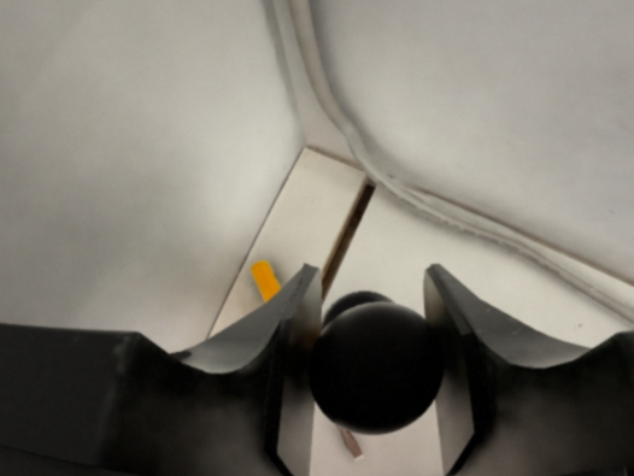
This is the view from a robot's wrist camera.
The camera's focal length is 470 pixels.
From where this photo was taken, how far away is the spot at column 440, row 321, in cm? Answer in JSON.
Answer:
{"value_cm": 11.4}
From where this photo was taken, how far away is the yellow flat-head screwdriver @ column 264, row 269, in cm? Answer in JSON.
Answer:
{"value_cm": 29.0}
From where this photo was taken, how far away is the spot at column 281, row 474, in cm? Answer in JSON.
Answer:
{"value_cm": 9.5}
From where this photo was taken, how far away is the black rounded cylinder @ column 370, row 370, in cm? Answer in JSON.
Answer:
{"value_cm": 9.6}
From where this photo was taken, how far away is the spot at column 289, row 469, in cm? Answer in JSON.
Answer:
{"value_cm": 9.1}
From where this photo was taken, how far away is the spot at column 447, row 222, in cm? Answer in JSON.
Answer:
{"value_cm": 29.3}
